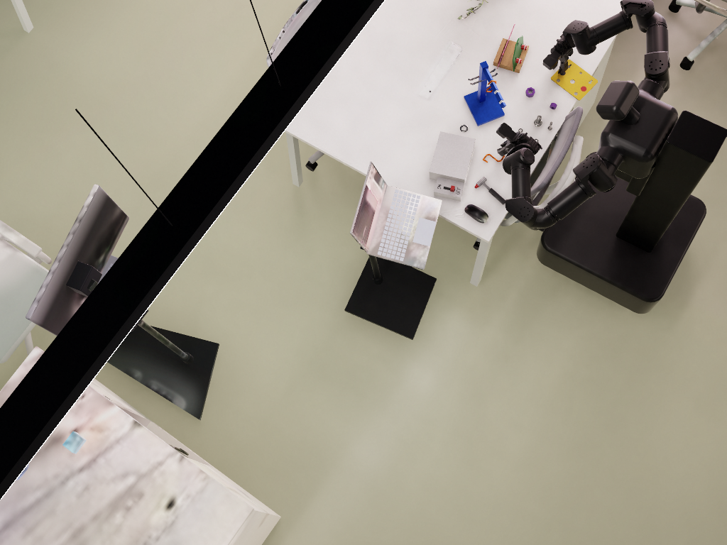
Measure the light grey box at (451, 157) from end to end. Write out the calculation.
Actual span ≈ 28.0 cm
Endpoints: (442, 197), (458, 134)
Span in the image = √((458 - 442)² + (197 - 134)²) = 65 px
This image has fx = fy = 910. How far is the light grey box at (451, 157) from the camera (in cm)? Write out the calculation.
Depth = focal length × actual span / span in the image = 910 × 28.0 / 65 = 392.0 cm
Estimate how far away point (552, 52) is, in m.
3.84
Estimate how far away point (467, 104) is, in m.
4.04
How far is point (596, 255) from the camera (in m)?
4.23
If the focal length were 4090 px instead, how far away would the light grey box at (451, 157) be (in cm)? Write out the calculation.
Depth = focal length × actual span / span in the image = 4090 × 28.0 / 65 = 1761.8 cm
